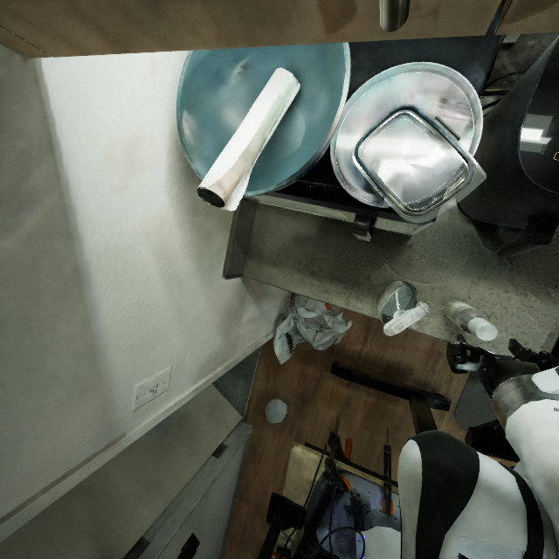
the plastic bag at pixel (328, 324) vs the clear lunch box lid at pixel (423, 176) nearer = clear lunch box lid
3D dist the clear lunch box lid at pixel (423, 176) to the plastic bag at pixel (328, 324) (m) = 0.989
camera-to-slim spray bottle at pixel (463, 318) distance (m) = 0.521
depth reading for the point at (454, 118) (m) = 0.387
